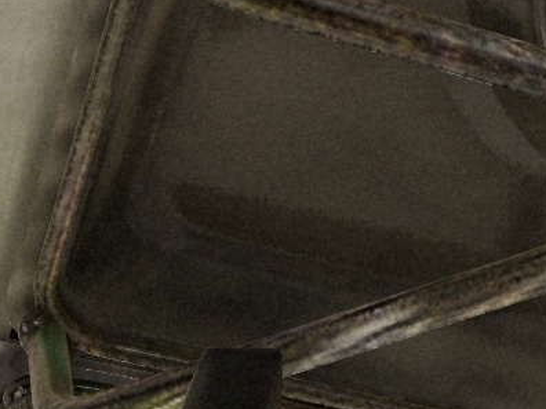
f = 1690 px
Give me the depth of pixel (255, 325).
Approximately 32.8 cm.
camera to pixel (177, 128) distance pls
Approximately 31.4 cm.
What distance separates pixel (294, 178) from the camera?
Approximately 32.0 cm.
